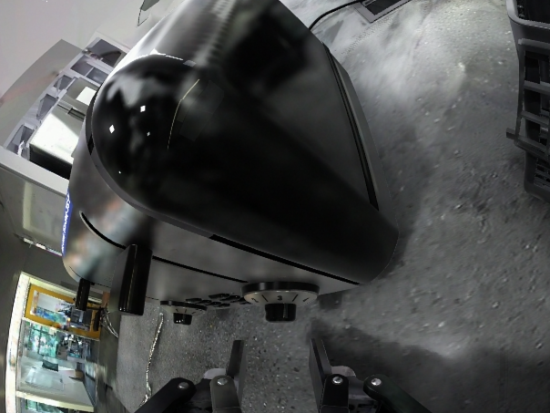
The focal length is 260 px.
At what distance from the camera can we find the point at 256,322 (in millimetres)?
230

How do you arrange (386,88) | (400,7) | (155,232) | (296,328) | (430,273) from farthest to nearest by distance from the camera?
(400,7) > (386,88) > (296,328) > (430,273) > (155,232)

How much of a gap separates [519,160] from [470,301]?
3.87 inches

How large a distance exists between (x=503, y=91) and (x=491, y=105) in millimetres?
19

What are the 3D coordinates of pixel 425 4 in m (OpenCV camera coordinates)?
(0.194, -0.260, 0.213)

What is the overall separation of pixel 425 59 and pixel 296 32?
14.1 cm

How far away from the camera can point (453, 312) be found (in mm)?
118

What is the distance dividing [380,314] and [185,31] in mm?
188

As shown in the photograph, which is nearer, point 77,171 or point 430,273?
point 77,171

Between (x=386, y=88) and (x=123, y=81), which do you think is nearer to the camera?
(x=123, y=81)

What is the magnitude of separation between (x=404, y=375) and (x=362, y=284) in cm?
7.2

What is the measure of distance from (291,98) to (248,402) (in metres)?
0.25

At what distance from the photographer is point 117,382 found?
1.537 ft

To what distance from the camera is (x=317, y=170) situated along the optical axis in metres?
0.09

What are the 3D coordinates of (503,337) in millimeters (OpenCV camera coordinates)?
(129, 73, 89)

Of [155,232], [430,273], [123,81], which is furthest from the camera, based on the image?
[430,273]

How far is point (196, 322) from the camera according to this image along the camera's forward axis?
30.2cm

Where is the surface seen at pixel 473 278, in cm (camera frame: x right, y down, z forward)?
(12.0, 4.3, 11.7)

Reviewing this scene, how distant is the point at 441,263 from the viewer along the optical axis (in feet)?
0.45

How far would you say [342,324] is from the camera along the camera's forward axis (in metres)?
0.17

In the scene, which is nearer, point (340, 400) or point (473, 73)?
point (340, 400)

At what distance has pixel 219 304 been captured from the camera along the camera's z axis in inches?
8.36

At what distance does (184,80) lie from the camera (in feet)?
0.20
